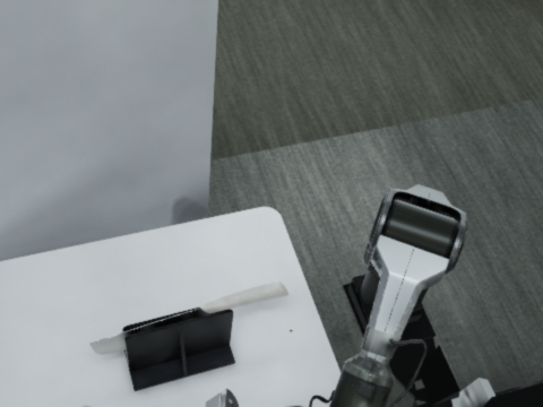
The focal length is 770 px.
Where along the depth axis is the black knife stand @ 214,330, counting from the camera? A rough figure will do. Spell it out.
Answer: forty-five inches
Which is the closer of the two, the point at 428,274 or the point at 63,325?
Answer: the point at 428,274
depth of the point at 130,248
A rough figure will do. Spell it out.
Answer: fifty-one inches
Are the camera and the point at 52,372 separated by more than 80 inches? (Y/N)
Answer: N
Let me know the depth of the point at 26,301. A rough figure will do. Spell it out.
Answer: forty-eight inches
